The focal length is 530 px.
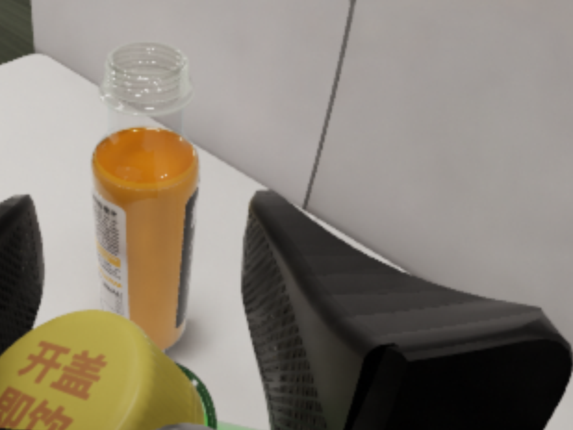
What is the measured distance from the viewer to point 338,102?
1.222 feet

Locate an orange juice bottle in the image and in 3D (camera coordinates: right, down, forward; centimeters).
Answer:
(152, 269), at (-6.5, 2.8, 25.9)

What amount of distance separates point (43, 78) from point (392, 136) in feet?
1.274

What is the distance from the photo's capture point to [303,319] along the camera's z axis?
0.216ft

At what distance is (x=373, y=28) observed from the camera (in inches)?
12.85

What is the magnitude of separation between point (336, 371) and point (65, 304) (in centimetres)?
31.4

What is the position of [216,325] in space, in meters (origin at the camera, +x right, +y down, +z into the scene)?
(-0.044, 0.072, 0.340)

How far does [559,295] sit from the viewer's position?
13.29 inches

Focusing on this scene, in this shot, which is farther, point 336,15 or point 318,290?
point 336,15

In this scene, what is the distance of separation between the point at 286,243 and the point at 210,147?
1.322ft

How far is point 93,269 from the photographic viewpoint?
1.156 feet

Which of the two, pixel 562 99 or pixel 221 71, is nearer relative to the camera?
pixel 562 99

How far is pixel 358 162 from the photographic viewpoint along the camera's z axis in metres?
0.388

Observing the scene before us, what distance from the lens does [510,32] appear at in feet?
0.908

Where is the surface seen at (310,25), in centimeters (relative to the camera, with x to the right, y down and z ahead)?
(1.9, -12.8, 34.8)

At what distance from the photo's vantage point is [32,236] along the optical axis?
9.6 cm

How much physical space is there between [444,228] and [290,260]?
31.7 cm

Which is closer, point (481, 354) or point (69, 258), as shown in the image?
point (481, 354)
